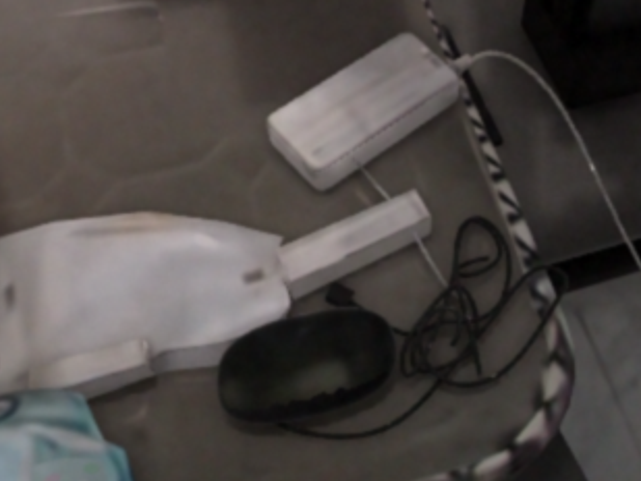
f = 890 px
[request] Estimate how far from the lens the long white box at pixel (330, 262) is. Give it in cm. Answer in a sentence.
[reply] Seen from the camera, the long white box at pixel (330, 262) lies at a depth of 61.9 cm.
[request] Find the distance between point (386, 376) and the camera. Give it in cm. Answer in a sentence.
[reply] Point (386, 376) is at a depth of 57.4 cm.
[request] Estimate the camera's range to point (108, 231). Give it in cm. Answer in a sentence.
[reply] The range from the camera to point (108, 231) is 65.3 cm.
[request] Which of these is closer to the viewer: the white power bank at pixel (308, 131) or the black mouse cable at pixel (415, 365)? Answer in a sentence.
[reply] Of the white power bank at pixel (308, 131) and the black mouse cable at pixel (415, 365), nearest the camera position is the black mouse cable.
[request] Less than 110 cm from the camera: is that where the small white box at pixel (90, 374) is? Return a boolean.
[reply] True
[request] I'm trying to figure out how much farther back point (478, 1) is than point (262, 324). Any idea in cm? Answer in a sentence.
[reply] Relative to the camera, point (478, 1) is deeper than point (262, 324) by 55.6 cm.
